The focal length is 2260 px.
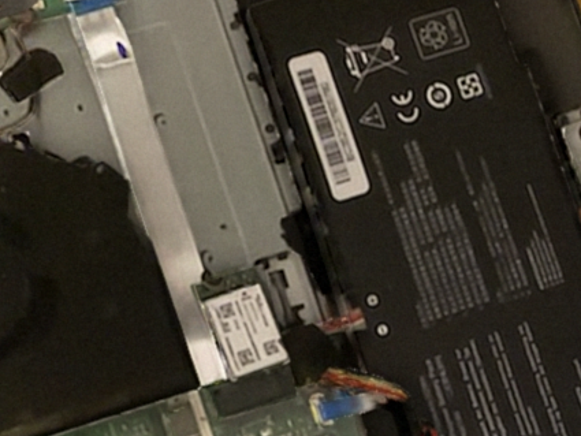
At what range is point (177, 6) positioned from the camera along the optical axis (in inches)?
23.88

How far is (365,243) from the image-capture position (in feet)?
1.95

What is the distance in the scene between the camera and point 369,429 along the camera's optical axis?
594mm

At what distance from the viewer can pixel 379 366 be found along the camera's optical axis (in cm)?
58.8

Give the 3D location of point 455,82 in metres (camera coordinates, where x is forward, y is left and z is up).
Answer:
(0.605, -0.044, 0.036)

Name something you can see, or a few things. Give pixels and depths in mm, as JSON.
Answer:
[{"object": "laptop battery", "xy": [393, 197], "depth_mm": 596}]

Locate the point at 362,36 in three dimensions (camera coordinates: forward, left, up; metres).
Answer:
(0.604, -0.019, 0.048)

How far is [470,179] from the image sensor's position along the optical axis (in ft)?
1.97

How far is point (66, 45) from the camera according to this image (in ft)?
1.97

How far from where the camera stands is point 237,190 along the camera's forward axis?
599 mm

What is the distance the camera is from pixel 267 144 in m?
0.60
